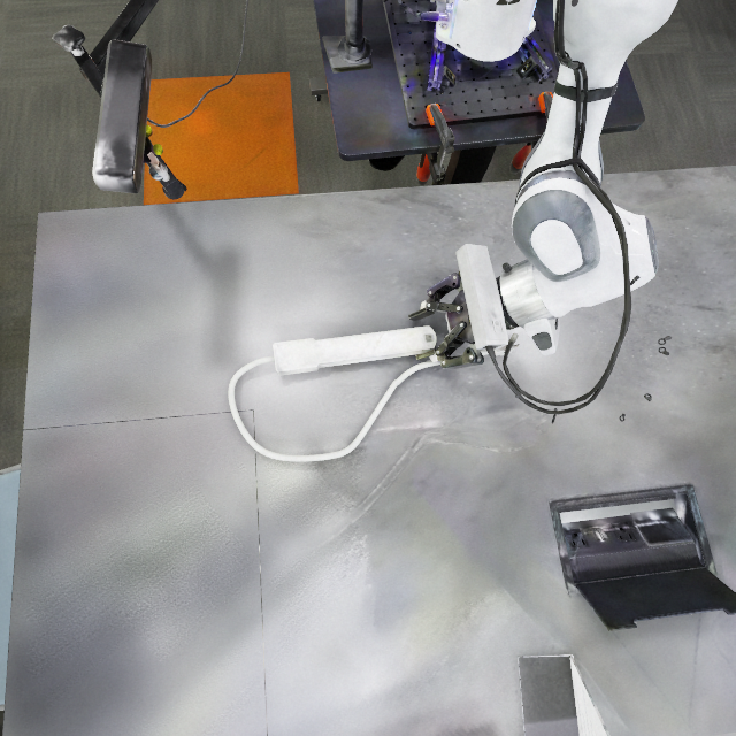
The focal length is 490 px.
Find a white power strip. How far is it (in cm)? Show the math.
Location: (382, 347)
Edge pixels: (275, 359), (436, 338)
Size in pixels = sqrt((436 - 275)**2 + (359 - 338)**2) = 162 px
True size ~ 25.7 cm
Distance = focal length * true size / size in pixels = 490 * 25.7 / 162 = 77.7 cm
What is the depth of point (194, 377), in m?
0.79
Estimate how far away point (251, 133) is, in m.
2.06
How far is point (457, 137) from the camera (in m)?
0.93
